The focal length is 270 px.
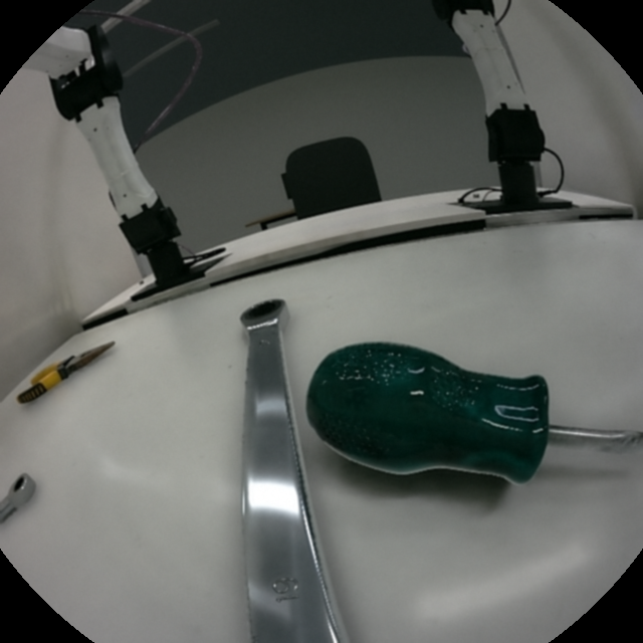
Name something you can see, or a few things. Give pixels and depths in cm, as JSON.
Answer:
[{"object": "green short screwdriver", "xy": [424, 424], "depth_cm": 4.9}, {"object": "large silver ratchet wrench", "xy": [275, 612], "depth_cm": 3.1}]

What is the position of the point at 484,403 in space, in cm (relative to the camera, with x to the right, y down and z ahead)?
(3.4, 1.7, 4.8)

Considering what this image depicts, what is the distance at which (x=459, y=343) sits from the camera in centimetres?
10.8

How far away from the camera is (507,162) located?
0.296m

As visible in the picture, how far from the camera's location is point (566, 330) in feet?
0.293

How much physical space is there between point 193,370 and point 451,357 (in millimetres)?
139

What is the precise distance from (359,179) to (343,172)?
9.2 centimetres

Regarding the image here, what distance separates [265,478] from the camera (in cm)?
6.5

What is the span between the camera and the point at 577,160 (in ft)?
1.130

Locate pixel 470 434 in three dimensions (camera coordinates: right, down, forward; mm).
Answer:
(30, 23, 45)

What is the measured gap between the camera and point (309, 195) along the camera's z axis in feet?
4.333

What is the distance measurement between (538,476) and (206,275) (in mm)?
423

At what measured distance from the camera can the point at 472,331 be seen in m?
0.113

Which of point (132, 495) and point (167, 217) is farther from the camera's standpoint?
point (167, 217)

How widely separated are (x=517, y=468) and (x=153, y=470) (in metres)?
0.120

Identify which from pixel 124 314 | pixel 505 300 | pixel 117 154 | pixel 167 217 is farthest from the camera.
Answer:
pixel 124 314

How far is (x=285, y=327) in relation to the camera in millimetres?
163

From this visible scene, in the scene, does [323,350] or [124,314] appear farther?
[124,314]
